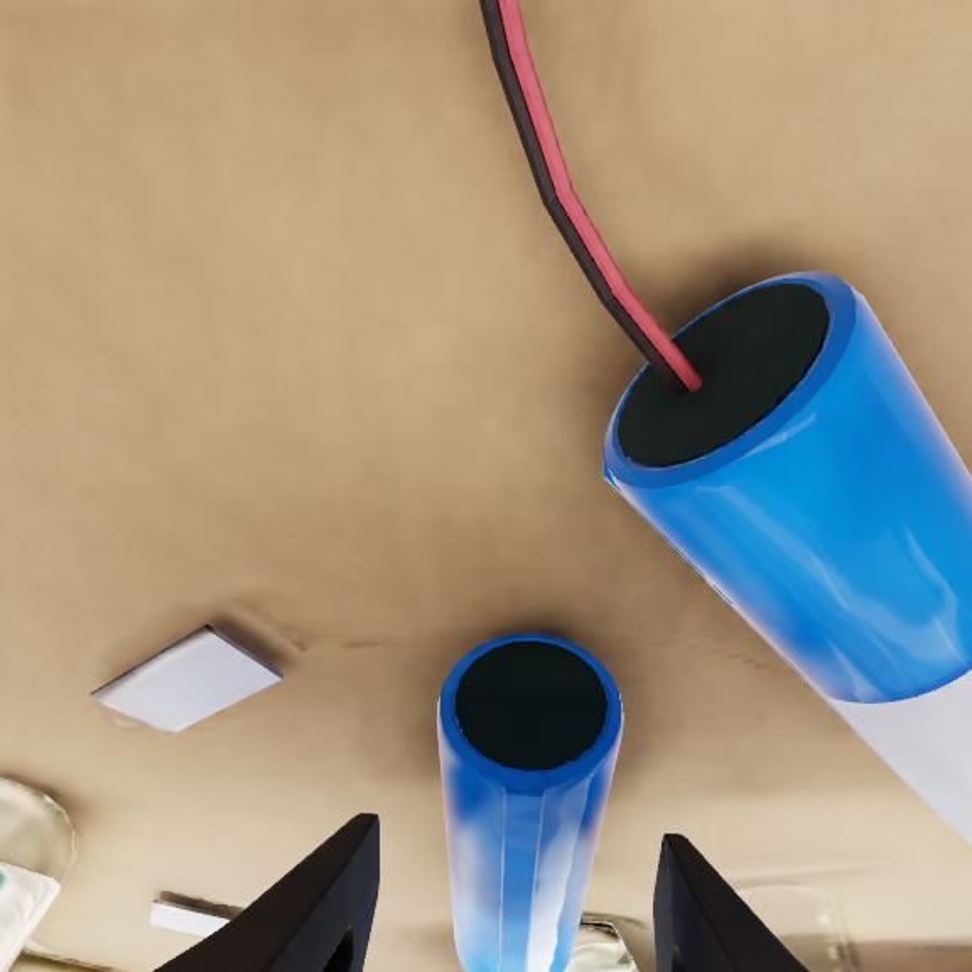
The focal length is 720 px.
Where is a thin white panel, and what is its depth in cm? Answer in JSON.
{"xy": [149, 696], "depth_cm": 10.4}
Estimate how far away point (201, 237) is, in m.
0.062
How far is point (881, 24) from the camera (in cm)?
4.9
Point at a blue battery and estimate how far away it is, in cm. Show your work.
Location: (510, 866)
Edge pixels: (445, 817), (603, 817)
Apparent span = 603 - 445 = 158 px
True span ≈ 2.0 cm
Distance = focal length * true span / apparent span = 720 * 2.0 / 158 = 9.1 cm
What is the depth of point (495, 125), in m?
0.055
